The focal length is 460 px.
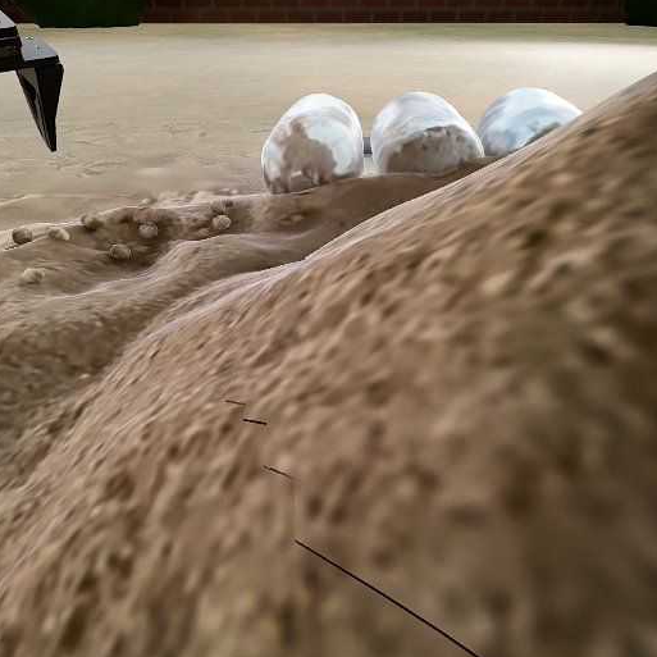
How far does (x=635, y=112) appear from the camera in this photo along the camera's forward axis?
0.108m

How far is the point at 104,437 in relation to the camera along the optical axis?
0.166 m

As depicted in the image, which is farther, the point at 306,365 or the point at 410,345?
the point at 306,365

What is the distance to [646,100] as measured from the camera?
110 millimetres

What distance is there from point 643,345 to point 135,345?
0.827 feet

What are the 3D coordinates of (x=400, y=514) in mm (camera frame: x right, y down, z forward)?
(11, 30, 74)

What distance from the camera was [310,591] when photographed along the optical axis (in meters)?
0.074

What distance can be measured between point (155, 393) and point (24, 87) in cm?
35.2

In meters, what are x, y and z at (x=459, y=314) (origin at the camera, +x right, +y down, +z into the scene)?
(0.026, -0.003, 0.096)

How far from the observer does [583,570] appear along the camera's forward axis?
59 mm

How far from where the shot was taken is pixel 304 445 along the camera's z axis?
0.317 ft

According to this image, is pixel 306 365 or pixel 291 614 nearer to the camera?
pixel 291 614

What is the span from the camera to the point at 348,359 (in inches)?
4.38

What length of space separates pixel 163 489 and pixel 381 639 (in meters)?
0.072

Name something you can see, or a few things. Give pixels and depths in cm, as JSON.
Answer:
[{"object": "white rounded container", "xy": [319, 129], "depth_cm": 51.6}]

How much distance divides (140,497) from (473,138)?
0.522 m

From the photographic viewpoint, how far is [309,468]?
0.300 feet

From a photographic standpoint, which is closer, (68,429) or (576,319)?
(576,319)
